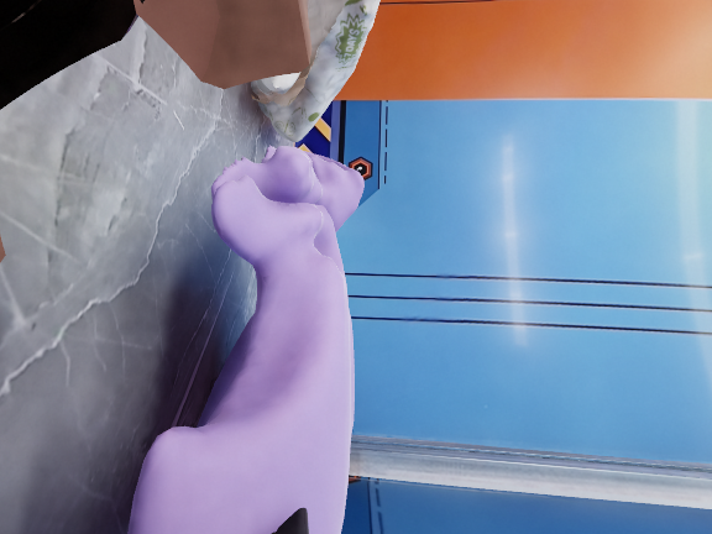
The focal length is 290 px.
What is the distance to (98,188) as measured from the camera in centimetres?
11.7

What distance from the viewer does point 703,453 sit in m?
0.47

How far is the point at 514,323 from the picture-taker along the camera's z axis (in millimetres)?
489

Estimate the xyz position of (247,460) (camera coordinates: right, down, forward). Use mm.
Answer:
(-20, 35, 54)

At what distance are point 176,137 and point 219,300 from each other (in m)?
0.12

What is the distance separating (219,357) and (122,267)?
5.06 inches

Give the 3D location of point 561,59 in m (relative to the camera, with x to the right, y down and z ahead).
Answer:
(0.364, -0.374, 0.535)

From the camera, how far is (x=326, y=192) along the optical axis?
0.15 m

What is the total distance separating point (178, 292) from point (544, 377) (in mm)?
521

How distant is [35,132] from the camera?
92mm

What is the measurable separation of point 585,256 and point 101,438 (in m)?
0.62

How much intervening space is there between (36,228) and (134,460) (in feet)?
0.41

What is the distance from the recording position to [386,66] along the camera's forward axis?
1.763 ft

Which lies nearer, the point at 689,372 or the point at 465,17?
the point at 689,372

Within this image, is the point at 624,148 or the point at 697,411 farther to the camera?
the point at 624,148

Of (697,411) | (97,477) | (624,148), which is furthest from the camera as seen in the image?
(624,148)

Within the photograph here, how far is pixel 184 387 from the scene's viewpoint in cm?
19.1

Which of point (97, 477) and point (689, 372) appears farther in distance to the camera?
point (689, 372)

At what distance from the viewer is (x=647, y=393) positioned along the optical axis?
1.561ft

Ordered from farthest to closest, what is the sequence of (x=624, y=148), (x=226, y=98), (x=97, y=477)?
1. (x=624, y=148)
2. (x=226, y=98)
3. (x=97, y=477)

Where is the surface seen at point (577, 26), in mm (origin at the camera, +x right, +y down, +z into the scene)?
(397, -438, 540)

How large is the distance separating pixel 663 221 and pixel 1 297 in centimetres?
74.7

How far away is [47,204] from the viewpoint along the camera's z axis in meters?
0.10
